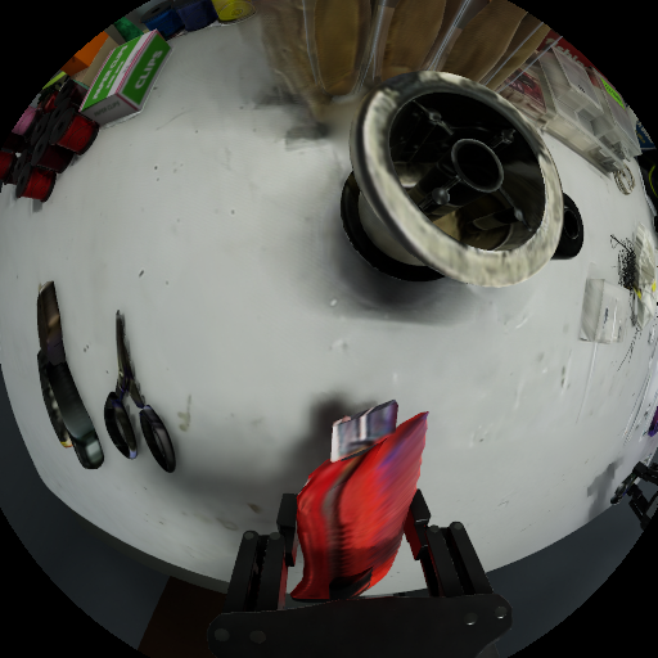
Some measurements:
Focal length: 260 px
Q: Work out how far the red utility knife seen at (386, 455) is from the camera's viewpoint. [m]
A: 0.073 m or so.
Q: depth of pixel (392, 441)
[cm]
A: It's roughly 7.6 cm from the lens.
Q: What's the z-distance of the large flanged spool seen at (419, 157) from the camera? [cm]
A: 10.1 cm or so.
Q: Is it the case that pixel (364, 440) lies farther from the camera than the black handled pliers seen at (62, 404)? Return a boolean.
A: False
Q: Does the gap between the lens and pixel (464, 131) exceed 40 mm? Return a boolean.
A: True
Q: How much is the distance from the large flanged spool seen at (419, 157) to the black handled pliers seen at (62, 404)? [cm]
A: Around 30.5 cm.
